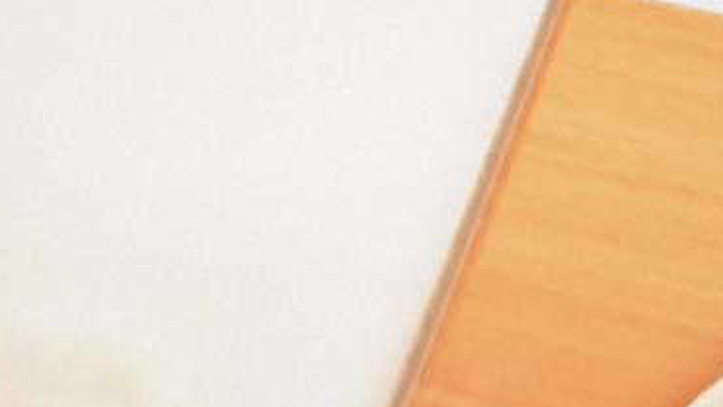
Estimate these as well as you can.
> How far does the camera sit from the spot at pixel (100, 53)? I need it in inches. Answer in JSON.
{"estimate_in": 16.1}
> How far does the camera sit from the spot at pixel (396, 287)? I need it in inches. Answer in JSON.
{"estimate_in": 13.6}
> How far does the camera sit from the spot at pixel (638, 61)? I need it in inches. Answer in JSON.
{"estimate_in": 14.1}
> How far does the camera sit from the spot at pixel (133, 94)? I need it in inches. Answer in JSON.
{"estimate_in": 15.6}
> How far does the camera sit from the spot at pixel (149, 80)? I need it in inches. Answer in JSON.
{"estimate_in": 15.8}
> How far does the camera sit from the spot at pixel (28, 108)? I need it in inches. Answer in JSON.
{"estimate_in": 15.6}
